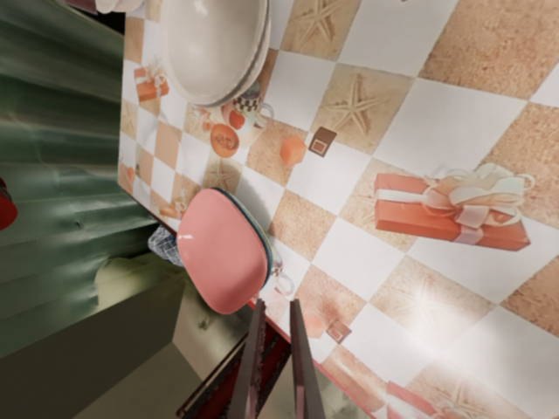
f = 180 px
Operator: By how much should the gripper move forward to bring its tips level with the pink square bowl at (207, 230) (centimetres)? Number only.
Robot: 15.0
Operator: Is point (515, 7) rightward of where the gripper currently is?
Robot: yes
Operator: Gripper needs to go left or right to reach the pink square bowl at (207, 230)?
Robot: left
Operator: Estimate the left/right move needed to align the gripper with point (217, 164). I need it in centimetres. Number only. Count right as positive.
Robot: -8.9
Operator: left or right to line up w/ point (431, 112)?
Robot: right
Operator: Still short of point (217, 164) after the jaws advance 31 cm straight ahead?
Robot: no
